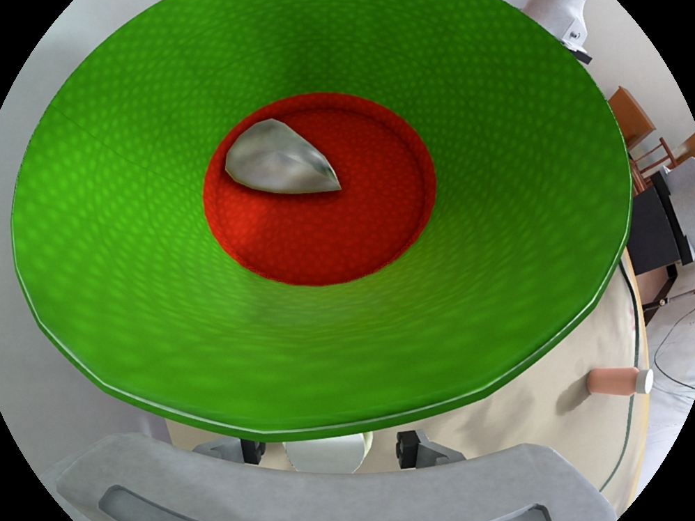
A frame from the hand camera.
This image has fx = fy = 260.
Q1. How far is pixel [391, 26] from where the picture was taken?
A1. 18.8 cm

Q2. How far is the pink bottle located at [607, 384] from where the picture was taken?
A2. 16.7 cm

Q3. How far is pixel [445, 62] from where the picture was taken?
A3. 18.7 cm

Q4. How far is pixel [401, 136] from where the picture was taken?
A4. 27.3 cm

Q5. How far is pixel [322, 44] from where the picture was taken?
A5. 21.7 cm

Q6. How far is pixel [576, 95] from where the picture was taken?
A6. 8.7 cm

